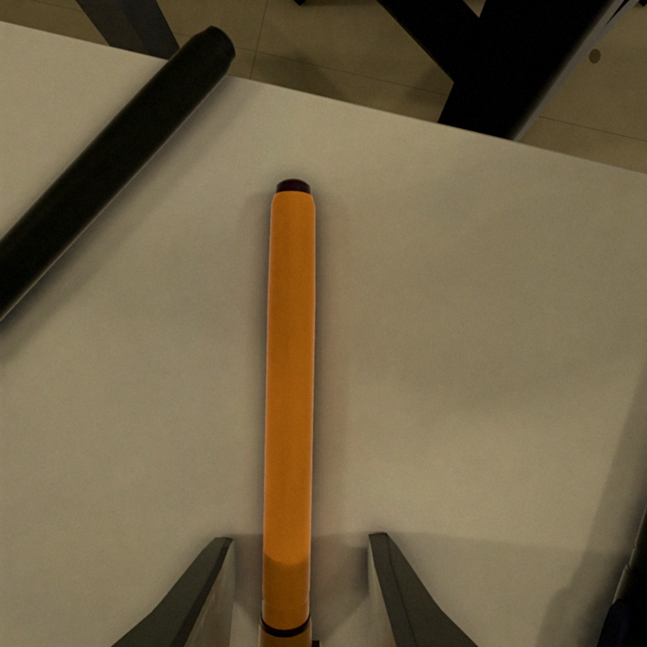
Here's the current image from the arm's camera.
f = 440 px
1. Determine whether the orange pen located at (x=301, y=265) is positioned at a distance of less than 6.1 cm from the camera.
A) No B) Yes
A)
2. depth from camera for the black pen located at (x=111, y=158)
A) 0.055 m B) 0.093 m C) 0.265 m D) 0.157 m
B)
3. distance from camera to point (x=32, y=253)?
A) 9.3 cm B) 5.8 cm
A)
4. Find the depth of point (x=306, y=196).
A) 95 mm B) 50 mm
A)
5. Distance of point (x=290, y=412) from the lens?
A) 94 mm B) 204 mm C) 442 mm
A)
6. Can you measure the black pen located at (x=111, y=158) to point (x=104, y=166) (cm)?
0.2 cm.
